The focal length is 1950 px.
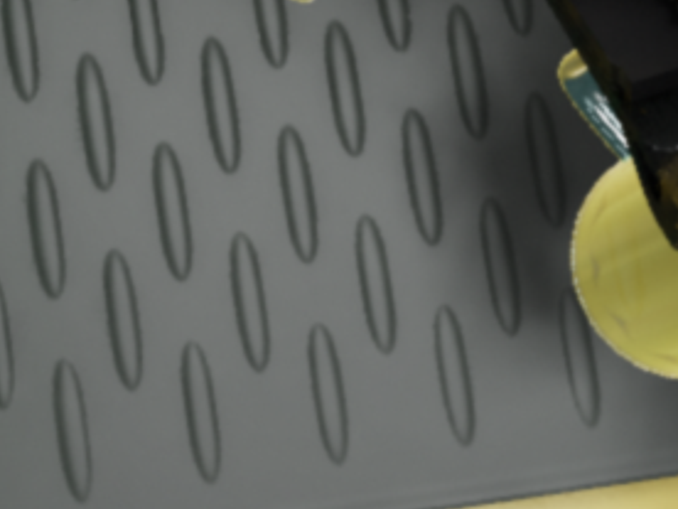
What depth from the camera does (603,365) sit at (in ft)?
2.046

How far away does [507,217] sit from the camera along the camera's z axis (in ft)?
2.057

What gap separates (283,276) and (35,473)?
99mm

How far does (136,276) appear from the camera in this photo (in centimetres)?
61.3

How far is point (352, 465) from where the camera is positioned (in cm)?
61.2

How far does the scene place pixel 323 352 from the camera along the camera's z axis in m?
0.614

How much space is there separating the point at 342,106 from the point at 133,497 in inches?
5.52

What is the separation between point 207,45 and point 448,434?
5.71 inches

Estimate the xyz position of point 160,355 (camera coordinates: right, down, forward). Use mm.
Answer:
(-56, 32, 610)

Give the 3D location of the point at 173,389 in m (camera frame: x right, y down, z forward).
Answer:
(-0.052, 0.042, 0.609)

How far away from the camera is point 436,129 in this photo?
2.062ft

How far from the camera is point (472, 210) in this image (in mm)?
626

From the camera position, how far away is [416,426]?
2.018ft

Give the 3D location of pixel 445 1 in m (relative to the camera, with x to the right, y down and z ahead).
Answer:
(0.035, -0.082, 0.635)

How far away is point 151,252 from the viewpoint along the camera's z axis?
614mm
